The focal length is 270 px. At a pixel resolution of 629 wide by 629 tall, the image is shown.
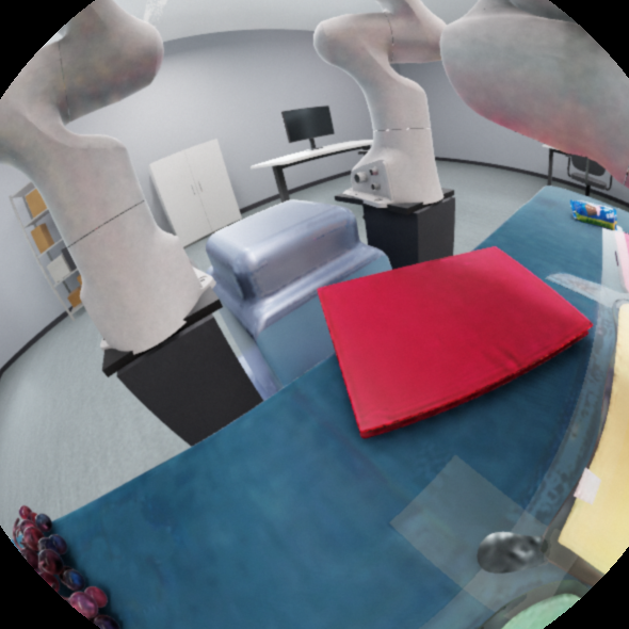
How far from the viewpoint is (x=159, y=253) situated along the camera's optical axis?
25.3 cm

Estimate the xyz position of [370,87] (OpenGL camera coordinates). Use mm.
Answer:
(92, 385, -330)

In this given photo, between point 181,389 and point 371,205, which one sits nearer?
point 181,389

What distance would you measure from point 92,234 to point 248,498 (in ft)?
0.859

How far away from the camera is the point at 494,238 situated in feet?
0.973

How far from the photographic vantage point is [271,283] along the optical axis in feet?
1.178

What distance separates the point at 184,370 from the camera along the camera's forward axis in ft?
0.960

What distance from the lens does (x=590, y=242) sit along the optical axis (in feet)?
0.798

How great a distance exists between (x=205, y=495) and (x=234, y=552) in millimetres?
43

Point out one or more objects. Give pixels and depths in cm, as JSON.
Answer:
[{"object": "blue packet", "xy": [599, 220], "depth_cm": 26.1}, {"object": "red notebook", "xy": [397, 376], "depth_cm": 16.3}]

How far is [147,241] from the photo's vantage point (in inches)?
9.33

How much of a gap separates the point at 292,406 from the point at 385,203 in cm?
39.8

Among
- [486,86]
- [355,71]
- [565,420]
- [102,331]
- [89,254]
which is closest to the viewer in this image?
[486,86]

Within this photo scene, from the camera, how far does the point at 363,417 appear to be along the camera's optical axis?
145 millimetres

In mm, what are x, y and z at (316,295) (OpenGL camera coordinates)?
(2, 27, -378)

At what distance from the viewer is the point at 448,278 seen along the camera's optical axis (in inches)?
9.07

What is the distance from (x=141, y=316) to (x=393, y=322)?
25.1 cm

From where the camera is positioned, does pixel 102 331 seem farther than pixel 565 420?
Yes
